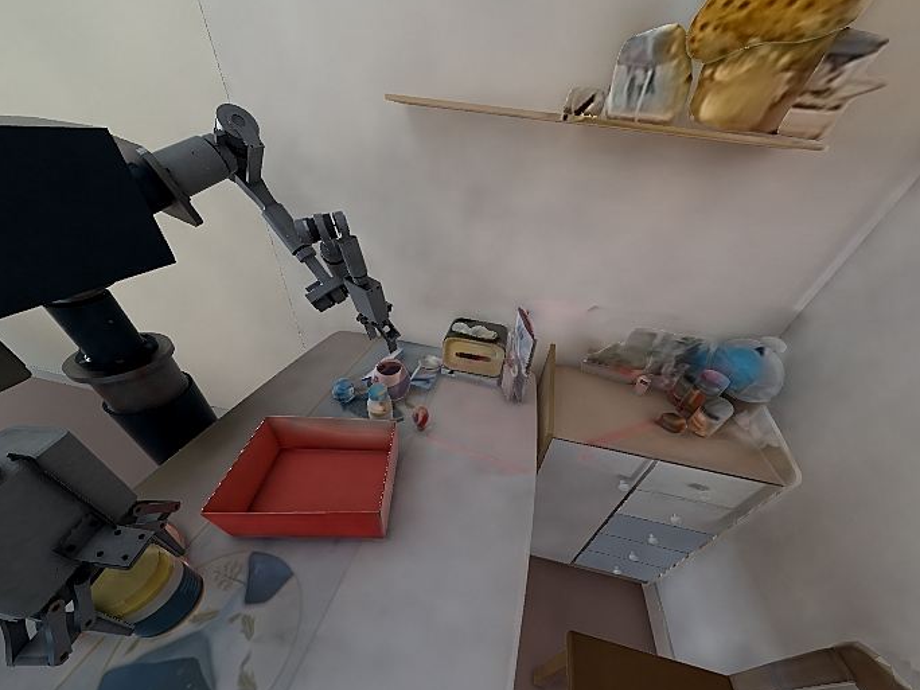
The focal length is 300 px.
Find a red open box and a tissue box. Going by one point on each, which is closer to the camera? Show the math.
Red open box: pixel (308, 486), depth ≈ 63.7 cm
Tissue box: pixel (502, 330), depth ≈ 93.0 cm
Comparison: 63.7 < 93.0
Answer: red open box
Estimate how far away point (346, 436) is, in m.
0.684
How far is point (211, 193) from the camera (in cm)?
89.6
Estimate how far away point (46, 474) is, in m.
0.208
